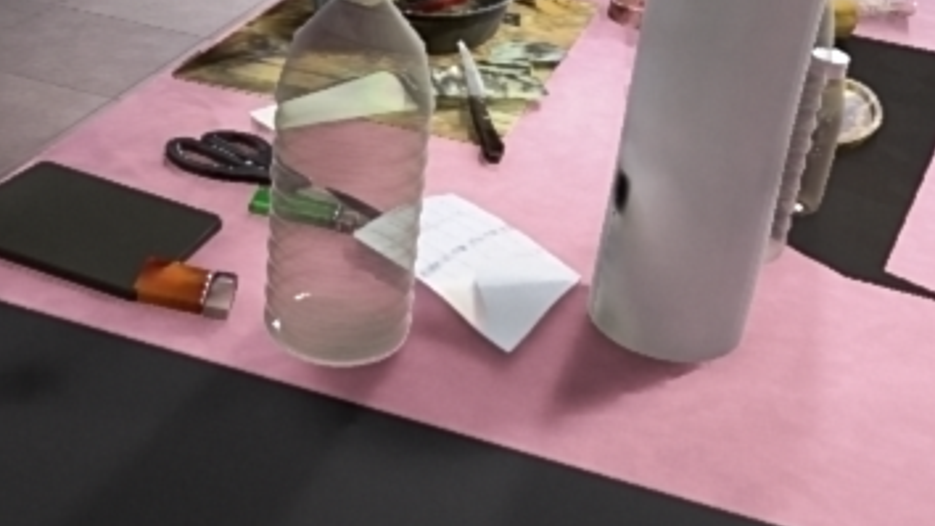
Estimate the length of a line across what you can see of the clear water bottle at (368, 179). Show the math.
Physical size ≈ 8.7 cm
Opposite edges: (270, 169), (424, 186)
Size in pixels = sqrt((424 - 270)^2 + (186 - 169)^2) = 155 px
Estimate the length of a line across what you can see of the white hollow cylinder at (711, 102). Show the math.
Physical size ≈ 9.6 cm
Opposite edges: (628, 87), (794, 118)
Size in pixels = sqrt((794 - 628)^2 + (118 - 87)^2) = 169 px
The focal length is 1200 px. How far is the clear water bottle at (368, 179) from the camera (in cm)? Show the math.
Depth = focal length * physical size / size in pixels = 1200 * 8.7 / 155 = 67.4 cm
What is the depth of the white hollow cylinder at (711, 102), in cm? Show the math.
Depth = focal length * physical size / size in pixels = 1200 * 9.6 / 169 = 68.2 cm
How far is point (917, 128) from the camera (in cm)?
112.5
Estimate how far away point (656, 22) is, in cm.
68.2
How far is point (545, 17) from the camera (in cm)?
130.6
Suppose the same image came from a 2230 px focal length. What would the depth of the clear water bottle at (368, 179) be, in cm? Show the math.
Depth = focal length * physical size / size in pixels = 2230 * 8.7 / 155 = 125.2 cm
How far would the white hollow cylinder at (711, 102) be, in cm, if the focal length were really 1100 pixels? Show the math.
Depth = focal length * physical size / size in pixels = 1100 * 9.6 / 169 = 62.5 cm
